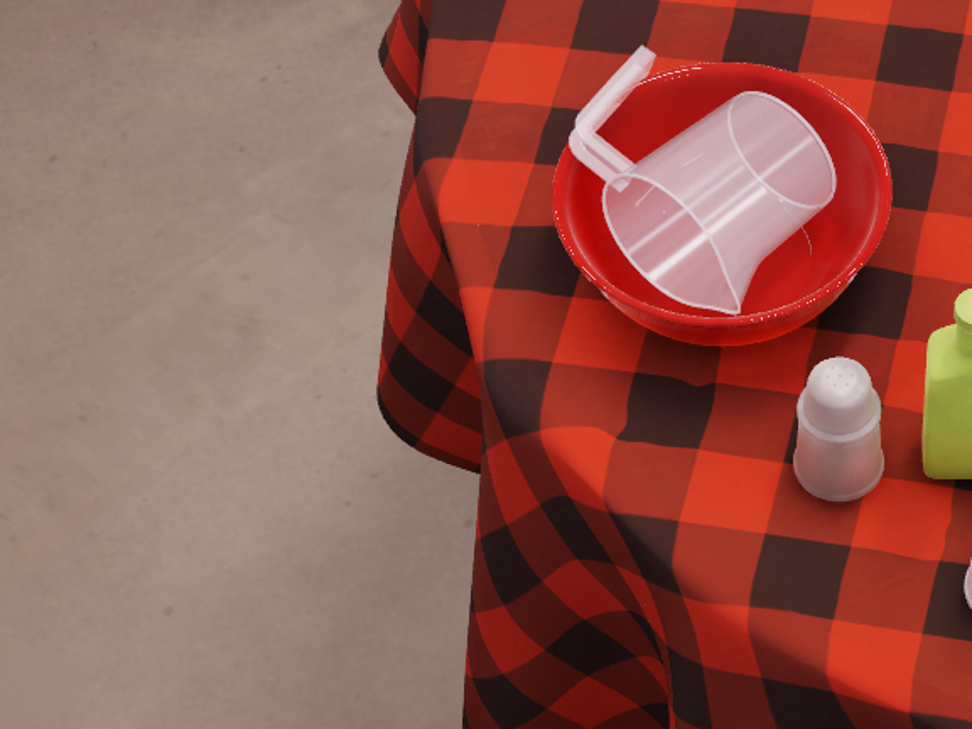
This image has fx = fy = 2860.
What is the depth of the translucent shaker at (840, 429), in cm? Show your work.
True span ≈ 3.7 cm
Opposite edges: (798, 429), (878, 429)
Apparent span = 878 - 798 = 80 px
Depth = focal length · true span / apparent span = 2860 · 3.7 / 80 = 132.3 cm
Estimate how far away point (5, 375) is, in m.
2.337
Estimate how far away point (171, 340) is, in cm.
234.7
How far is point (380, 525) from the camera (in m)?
2.228
